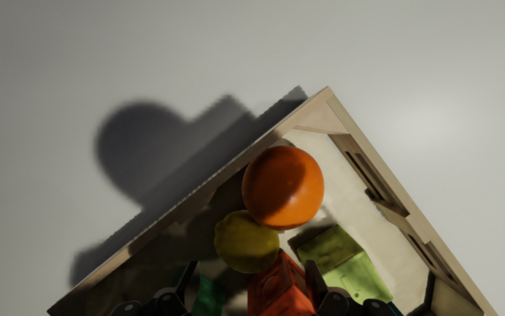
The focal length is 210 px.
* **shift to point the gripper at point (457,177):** 0.225 metres to the right; 0.063 metres up
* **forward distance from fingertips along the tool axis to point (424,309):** 0.055 metres
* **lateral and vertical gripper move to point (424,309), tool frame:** 0.197 metres to the right; 0.088 metres down
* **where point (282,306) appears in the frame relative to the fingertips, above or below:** below
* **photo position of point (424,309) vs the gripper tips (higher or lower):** lower
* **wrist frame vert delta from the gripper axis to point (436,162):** 0.080 metres up
